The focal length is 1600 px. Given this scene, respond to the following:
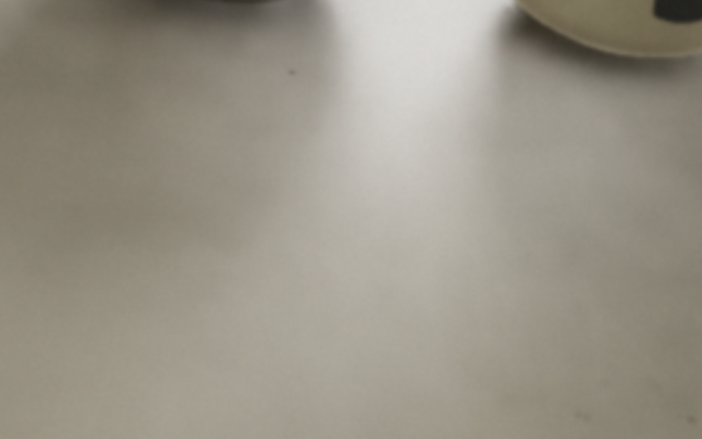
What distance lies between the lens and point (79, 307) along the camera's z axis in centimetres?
42.8

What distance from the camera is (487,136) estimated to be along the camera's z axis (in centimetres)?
54.4

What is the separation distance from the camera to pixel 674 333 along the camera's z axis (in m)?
0.464

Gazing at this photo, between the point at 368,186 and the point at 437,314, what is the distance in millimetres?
66

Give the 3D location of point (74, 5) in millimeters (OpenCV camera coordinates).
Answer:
(-98, -76, 573)

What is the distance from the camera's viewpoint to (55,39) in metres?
0.550

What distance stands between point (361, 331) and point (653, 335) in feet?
0.286

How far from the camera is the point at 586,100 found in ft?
1.898

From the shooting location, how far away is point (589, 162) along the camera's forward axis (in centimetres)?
54.0

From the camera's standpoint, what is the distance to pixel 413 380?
42.5 centimetres

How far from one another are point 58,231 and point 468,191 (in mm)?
133

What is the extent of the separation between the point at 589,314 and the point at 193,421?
0.424 ft

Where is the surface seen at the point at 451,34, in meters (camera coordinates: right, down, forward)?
(0.038, -0.070, 0.606)

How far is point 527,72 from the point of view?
590 mm

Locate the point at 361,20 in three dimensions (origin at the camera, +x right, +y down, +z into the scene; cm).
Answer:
(0.4, -7.5, 60.3)

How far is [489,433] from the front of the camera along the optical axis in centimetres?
41.2

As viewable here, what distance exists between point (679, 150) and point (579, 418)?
16.5 centimetres
